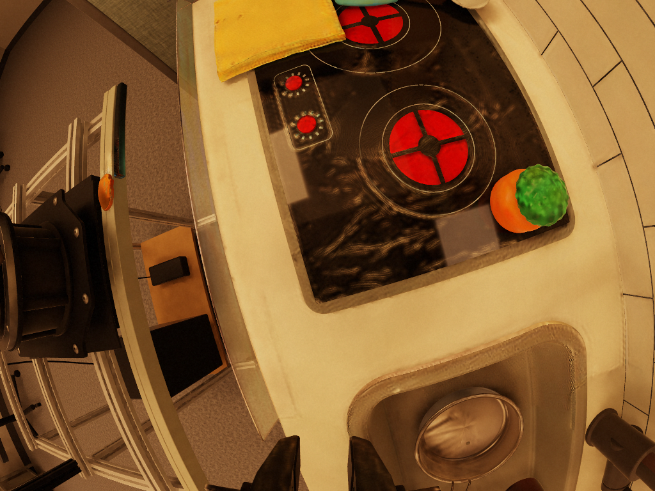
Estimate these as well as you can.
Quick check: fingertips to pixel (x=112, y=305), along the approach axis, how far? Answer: 0.092 metres ahead.
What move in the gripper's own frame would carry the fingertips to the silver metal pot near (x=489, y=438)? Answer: I'd say 0.156 metres to the right, 0.074 metres down and 0.082 metres forward.
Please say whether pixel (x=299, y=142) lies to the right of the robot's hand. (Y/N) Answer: N
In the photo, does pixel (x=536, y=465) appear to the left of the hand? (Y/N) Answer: N
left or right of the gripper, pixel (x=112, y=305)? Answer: Left!
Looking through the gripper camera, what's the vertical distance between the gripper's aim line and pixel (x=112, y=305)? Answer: That's 0.054 metres up, gripper frame.
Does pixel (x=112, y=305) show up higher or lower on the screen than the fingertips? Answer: In the photo, pixel (x=112, y=305) appears higher than the fingertips.
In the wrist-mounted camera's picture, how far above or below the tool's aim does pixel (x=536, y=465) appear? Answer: 0.117 metres down relative to the gripper axis.
